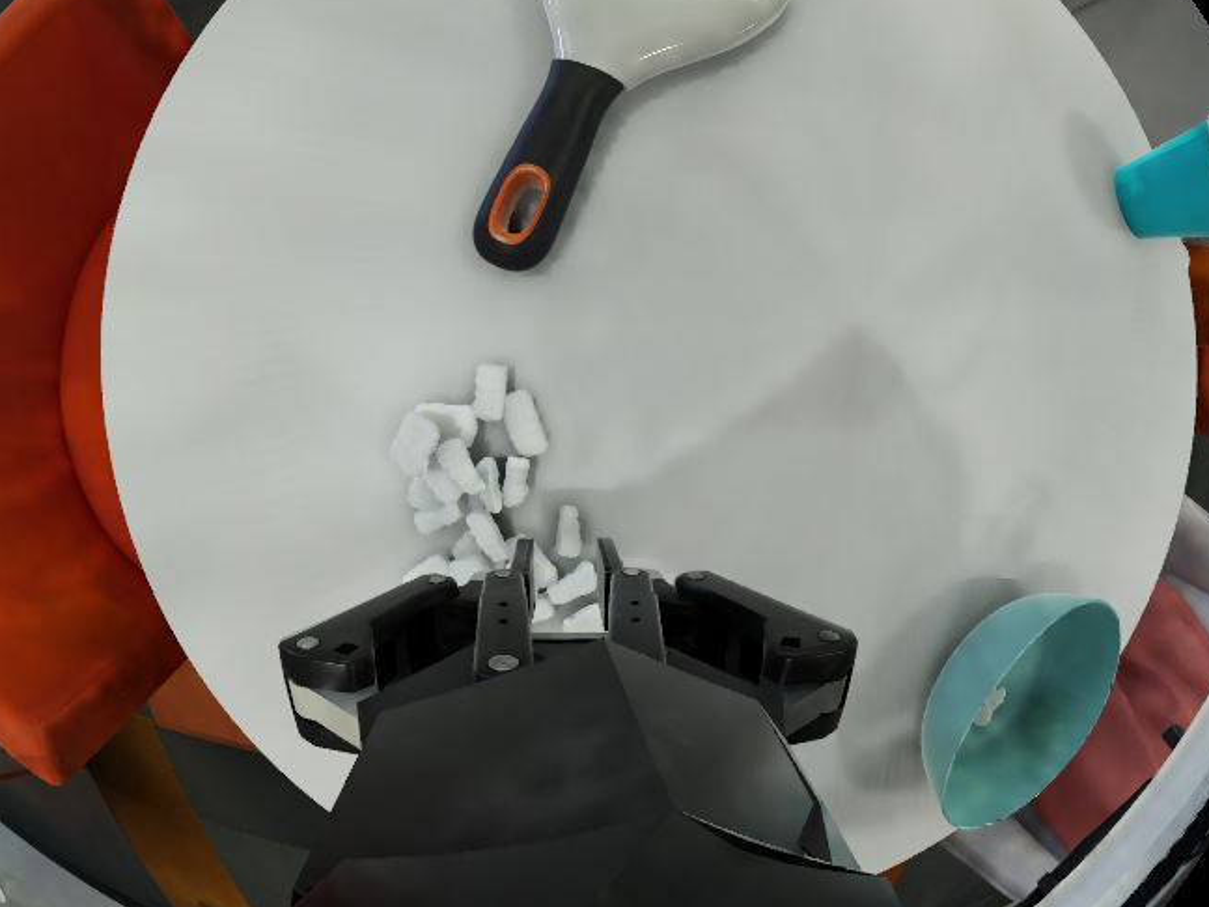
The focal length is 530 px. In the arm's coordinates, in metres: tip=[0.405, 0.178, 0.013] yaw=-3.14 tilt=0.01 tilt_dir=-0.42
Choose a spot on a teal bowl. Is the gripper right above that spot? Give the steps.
Teal bowl: pixel (1068, 659)
Spot straight below the gripper: (567, 530)
Error right in the image ≈ 0.367 m
Error up in the image ≈ -0.117 m
Image right, in the arm's axes = (cos(yaw), sin(yaw)) = (cos(-3.14), sin(-3.14)) = (-1.000, -0.002)
Image up, in the arm's axes = (-sin(yaw), cos(yaw)) = (0.002, -1.000)
Move = error right · image right + error up · image up = 0.367 · (-1.000, -0.002) + (-0.117) · (0.002, -1.000) = (-0.367, 0.116) m
New position = tip + move = (0.405, 0.178) + (-0.367, 0.116) = (0.038, 0.294) m
Length of the move = √((-0.367)² + 0.116²) = 0.385 m
Lined up (within 0.02 m)? 0.385 ≥ 0.02, so no
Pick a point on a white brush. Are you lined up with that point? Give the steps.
White brush: pixel (644, 21)
Spot straight below the gripper: (567, 530)
Error right in the image ≈ 0.036 m
Error up in the image ≈ 0.244 m
Image right, in the arm's axes = (cos(yaw), sin(yaw)) = (cos(-3.14), sin(-3.14)) = (-1.000, -0.002)
Image up, in the arm's axes = (-sin(yaw), cos(yaw)) = (0.002, -1.000)
Move = error right · image right + error up · image up = 0.036 · (-1.000, -0.002) + 0.244 · (0.002, -1.000) = (-0.036, -0.244) m
New position = tip + move = (0.405, 0.178) + (-0.036, -0.244) = (0.369, -0.066) m
Length of the move = √((-0.036)² + (-0.244)²) = 0.247 m
Lined up (within 0.02 m)? 0.247 ≥ 0.02, so no
